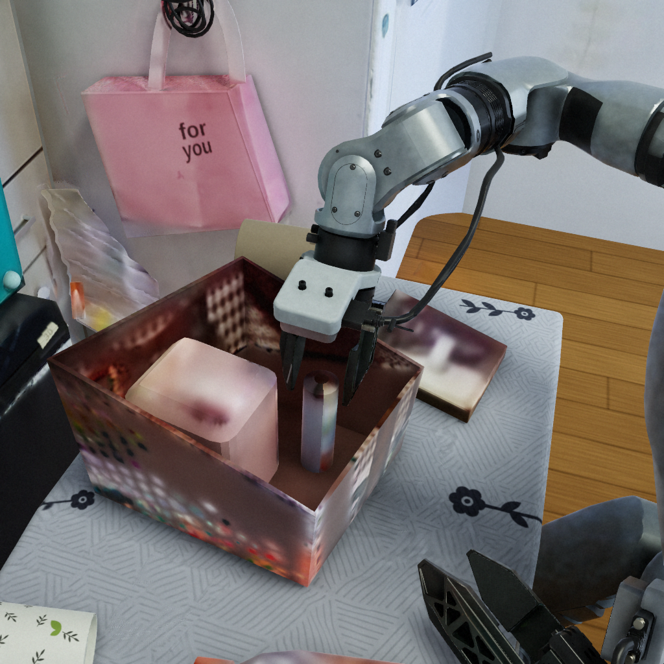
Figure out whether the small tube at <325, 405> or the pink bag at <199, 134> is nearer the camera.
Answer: The small tube is closer.
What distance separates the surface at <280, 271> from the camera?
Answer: The surface at <280, 271> sits about 82.3 centimetres away.
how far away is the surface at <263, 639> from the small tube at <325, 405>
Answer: Somewhere around 18.4 centimetres.
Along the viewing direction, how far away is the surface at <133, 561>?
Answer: Maybe 58.7 centimetres.
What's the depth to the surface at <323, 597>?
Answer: Maybe 57.1 centimetres.
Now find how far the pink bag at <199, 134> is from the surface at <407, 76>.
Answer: Around 53.4 centimetres.
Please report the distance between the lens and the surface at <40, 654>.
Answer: Somewhere near 47.1 centimetres.
